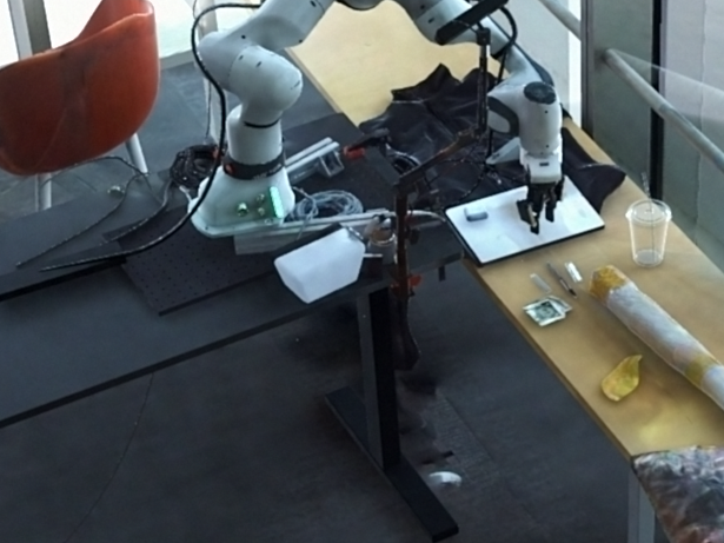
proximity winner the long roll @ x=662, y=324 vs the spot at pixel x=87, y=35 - the long roll @ x=662, y=324
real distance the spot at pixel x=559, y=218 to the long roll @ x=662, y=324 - 0.47 metres
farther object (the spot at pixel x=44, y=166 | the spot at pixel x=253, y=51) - the spot at pixel x=44, y=166
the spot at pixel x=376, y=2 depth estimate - 4.60 metres
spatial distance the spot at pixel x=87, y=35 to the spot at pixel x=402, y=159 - 1.42 metres
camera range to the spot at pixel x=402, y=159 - 5.02 metres
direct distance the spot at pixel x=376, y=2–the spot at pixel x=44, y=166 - 1.43 metres
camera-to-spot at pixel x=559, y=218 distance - 4.88 metres
